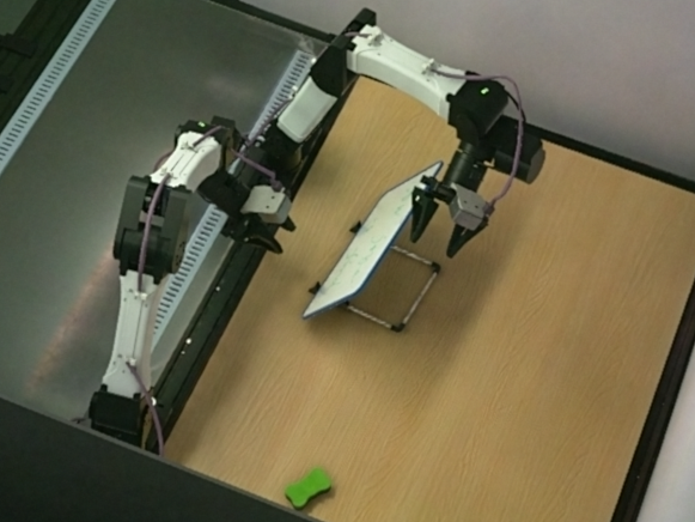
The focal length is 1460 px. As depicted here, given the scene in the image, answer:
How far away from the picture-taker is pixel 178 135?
7.519 feet

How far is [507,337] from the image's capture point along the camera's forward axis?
244.1 centimetres

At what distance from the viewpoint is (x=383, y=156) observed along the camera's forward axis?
2.63m

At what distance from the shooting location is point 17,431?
4.563 feet

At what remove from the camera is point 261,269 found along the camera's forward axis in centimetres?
249.4

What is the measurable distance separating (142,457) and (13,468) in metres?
0.24

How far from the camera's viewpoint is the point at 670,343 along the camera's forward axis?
96.28 inches

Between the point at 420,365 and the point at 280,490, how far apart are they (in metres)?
0.32

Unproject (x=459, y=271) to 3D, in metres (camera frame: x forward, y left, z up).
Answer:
(2.507, -0.194, -0.018)

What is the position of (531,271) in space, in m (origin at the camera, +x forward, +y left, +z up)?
(2.512, -0.319, -0.018)

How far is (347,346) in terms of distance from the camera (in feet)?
7.94

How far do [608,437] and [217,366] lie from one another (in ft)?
2.13

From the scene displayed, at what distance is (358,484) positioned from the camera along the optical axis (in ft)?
7.51

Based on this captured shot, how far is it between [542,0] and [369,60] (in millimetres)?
454

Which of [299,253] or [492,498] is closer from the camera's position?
[492,498]

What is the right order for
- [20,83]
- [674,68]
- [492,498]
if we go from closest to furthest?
[492,498] < [674,68] < [20,83]

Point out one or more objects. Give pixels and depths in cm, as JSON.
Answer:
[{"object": "whiteboard", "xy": [349, 263], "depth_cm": 240.9}]
